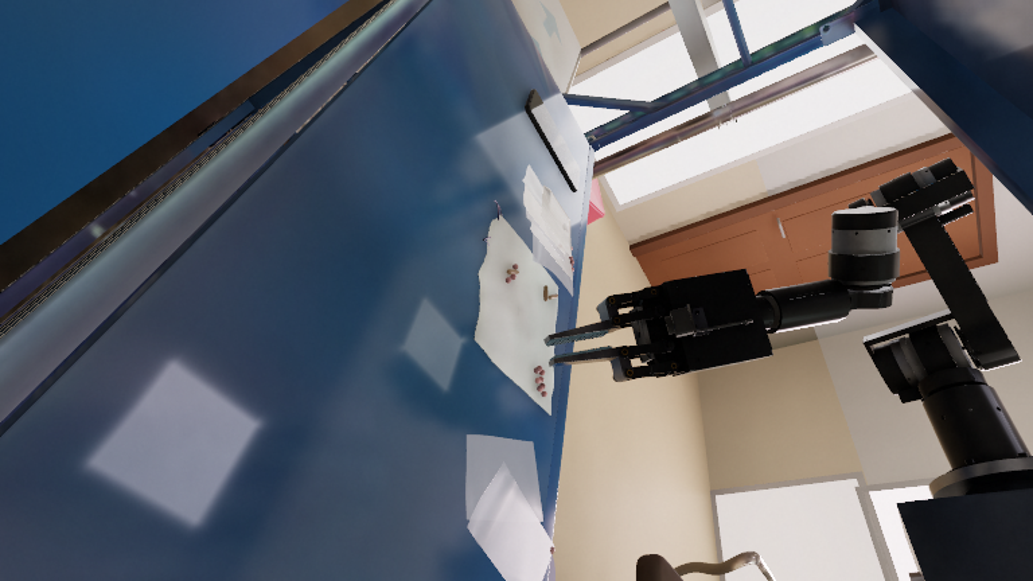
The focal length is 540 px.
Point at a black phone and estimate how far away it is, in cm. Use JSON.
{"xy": [542, 128], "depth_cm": 77.7}
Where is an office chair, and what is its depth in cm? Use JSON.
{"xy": [653, 564], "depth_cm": 145.2}
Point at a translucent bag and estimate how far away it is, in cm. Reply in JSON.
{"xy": [510, 526], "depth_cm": 41.9}
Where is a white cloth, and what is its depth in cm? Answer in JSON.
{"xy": [506, 335], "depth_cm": 51.9}
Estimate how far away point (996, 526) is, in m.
0.664
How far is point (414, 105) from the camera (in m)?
0.505
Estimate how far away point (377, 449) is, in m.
0.339
